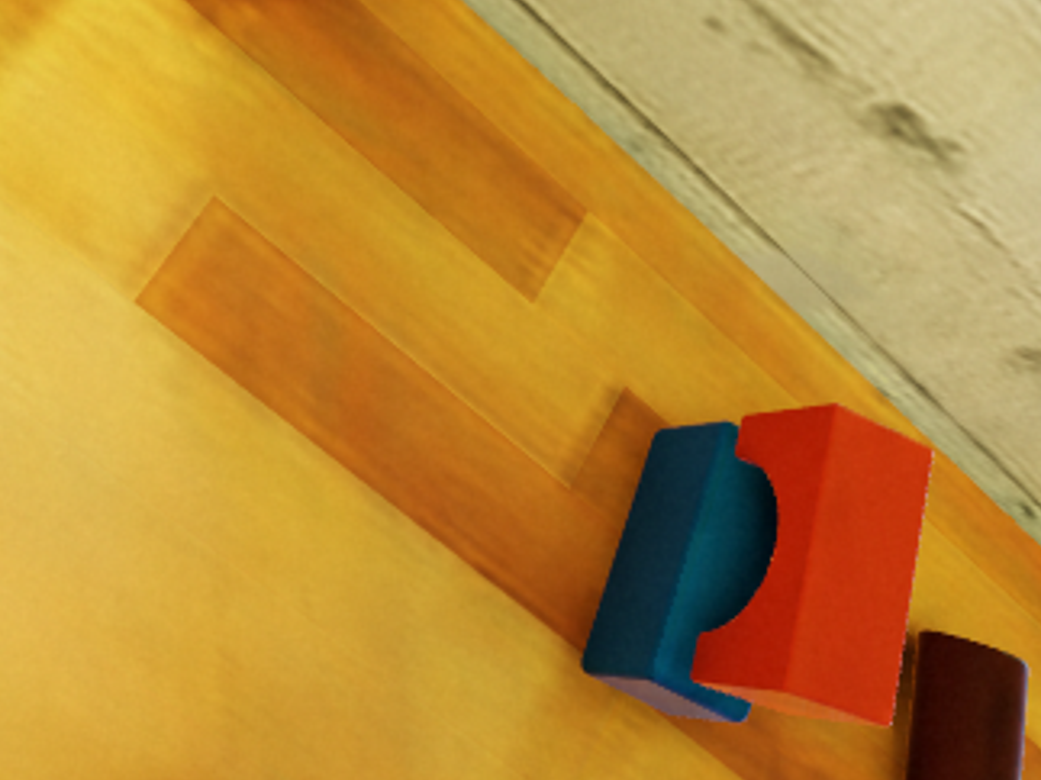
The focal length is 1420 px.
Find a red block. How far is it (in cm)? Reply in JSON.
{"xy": [846, 555], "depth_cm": 28.9}
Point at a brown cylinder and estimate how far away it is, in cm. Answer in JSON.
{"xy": [965, 736], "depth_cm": 34.6}
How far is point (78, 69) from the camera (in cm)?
28.9
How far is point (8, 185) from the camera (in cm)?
27.8
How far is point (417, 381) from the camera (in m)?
0.315
